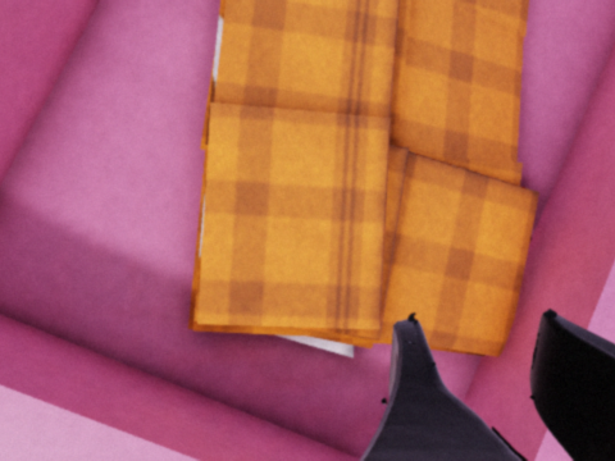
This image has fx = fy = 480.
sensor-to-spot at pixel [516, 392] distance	20.8 cm
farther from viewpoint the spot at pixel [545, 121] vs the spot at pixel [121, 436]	The spot at pixel [545, 121]
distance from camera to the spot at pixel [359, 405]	23.6 cm
